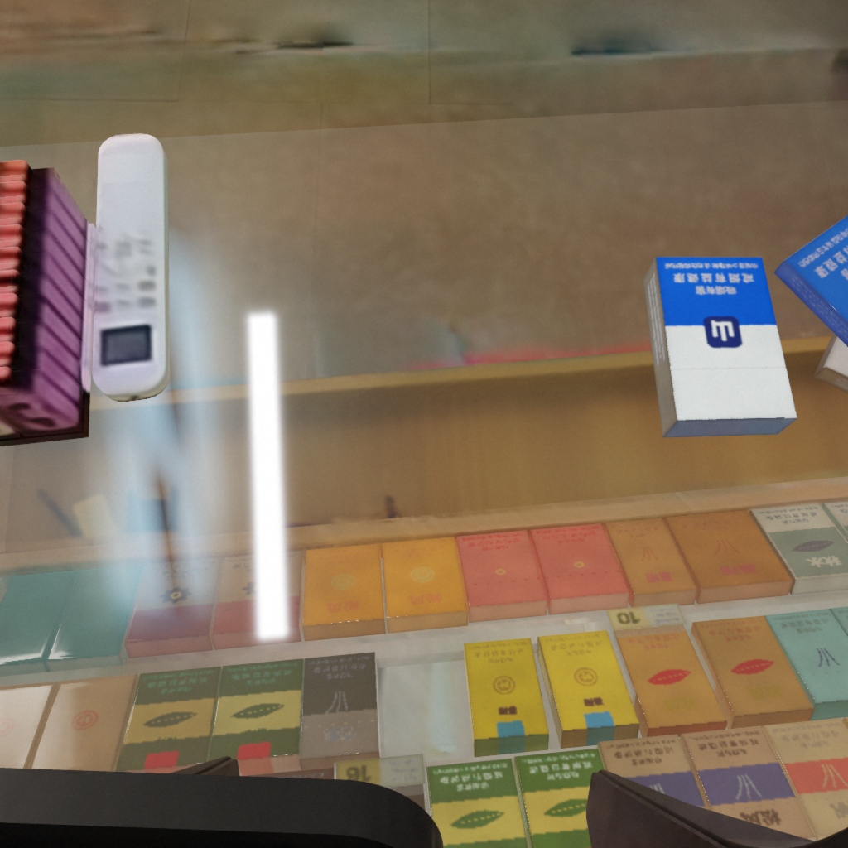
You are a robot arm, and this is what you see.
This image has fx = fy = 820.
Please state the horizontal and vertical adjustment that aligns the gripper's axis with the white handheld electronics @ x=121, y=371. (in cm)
Left by 14.3 centimeters, down by 1.6 centimeters
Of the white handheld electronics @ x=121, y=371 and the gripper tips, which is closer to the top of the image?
The white handheld electronics @ x=121, y=371
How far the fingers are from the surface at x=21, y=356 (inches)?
10.2 inches
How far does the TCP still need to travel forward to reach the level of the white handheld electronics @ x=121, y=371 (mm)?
236 millimeters
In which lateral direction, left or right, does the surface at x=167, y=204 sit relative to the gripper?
Left
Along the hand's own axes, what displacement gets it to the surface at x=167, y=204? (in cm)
Left by 13.8 centimeters, up by 4.4 centimeters, forward by 31.7 centimeters
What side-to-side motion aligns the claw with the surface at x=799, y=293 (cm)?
Right by 17.7 centimeters
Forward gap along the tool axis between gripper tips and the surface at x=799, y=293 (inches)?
11.0 inches
